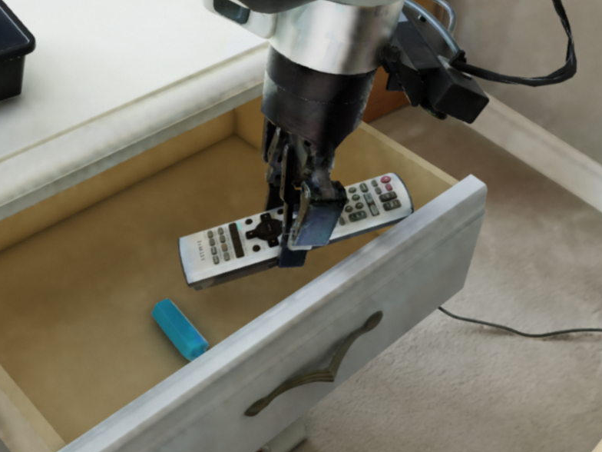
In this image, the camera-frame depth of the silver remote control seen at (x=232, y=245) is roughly 0.645 m.
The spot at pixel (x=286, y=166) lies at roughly 0.586 m from the camera.
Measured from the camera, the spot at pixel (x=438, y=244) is 0.648 m away.
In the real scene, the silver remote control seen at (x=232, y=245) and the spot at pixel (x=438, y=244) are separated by 0.165 m, point to point.
